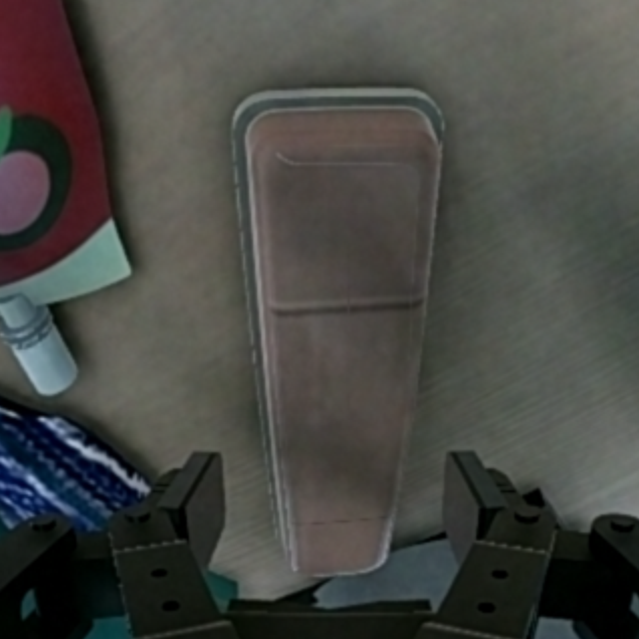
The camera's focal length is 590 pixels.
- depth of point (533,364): 197 millimeters.
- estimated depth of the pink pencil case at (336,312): 142 millimeters.
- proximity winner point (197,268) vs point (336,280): Point (336,280).
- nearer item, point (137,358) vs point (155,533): Point (155,533).
